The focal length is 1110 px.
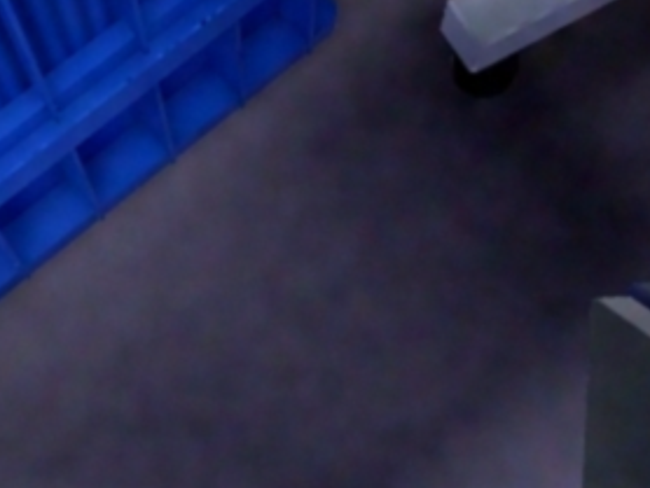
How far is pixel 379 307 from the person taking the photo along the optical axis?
0.892m

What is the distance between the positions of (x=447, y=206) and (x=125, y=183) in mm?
265

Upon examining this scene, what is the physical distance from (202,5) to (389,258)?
0.263 m

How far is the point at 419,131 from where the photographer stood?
94.3 centimetres

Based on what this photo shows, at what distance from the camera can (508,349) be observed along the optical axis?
0.884 m

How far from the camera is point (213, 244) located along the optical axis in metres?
0.904

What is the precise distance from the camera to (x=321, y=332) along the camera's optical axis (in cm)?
88.3

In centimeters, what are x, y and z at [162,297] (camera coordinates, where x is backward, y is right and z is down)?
(-88.7, -13.1, 4.3)

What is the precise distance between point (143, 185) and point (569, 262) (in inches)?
13.89

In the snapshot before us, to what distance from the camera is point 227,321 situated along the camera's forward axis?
34.77 inches

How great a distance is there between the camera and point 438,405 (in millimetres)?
868

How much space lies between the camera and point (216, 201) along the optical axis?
36.06 inches

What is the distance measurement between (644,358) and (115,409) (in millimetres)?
806

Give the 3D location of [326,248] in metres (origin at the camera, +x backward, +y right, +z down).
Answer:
(-0.906, 0.000, 0.004)

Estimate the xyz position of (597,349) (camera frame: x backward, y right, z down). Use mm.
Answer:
(-91, 22, 8)

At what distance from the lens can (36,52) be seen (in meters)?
0.692
